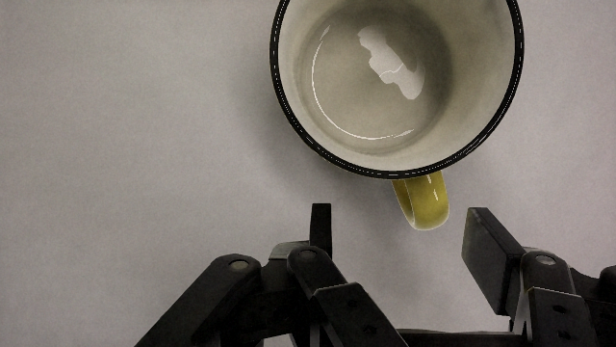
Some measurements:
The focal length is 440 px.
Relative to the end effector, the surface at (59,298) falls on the left.
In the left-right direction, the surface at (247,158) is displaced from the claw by 7 centimetres to the left.
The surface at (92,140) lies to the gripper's left.
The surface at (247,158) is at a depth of 26 centimetres.
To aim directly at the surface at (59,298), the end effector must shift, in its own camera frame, down.
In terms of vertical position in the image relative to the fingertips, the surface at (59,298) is further down.
